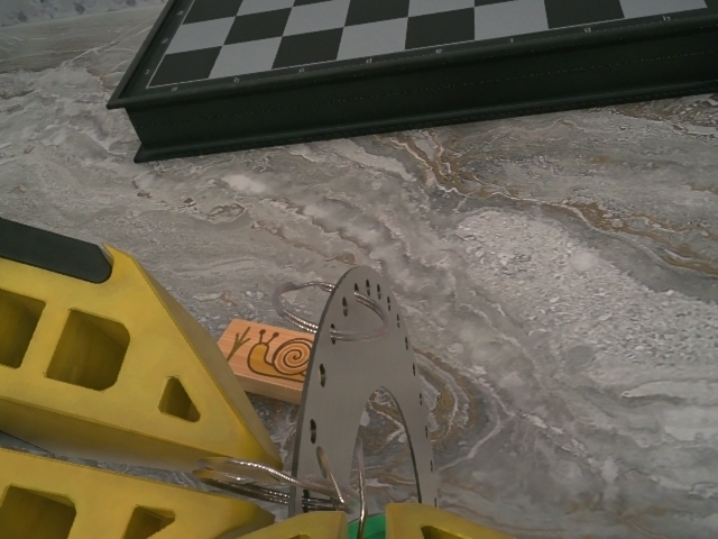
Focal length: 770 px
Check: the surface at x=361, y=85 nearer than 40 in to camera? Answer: Yes.
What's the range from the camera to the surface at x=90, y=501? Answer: About 4.0 in.
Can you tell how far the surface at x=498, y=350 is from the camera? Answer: About 12.5 in.
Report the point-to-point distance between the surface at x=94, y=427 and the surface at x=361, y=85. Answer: About 13.9 in.
